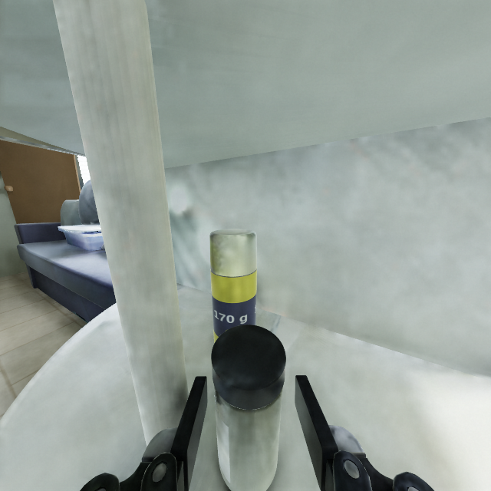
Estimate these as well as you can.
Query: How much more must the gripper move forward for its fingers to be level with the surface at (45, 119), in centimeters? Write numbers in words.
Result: five centimetres
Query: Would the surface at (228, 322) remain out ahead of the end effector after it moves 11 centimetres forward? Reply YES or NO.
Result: NO
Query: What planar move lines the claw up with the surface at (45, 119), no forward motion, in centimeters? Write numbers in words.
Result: eighteen centimetres to the left, then twenty centimetres up
